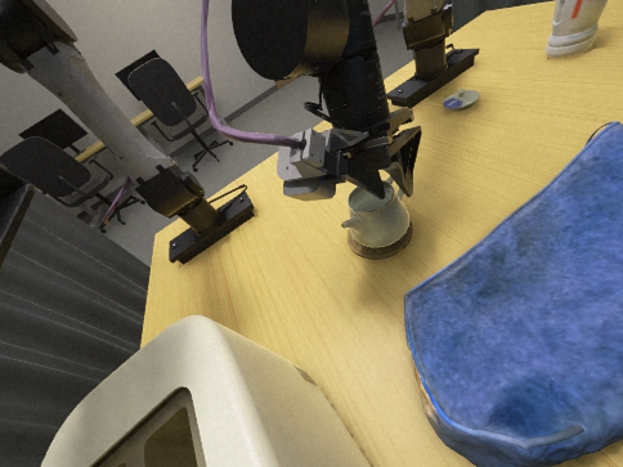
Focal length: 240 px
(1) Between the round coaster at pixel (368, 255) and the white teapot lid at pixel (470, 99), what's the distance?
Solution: about 38.3 cm
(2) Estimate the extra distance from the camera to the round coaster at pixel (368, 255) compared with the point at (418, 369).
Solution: about 11.8 cm
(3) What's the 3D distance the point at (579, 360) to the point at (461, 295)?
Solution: about 9.7 cm
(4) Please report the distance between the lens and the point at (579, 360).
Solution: about 16.6 cm
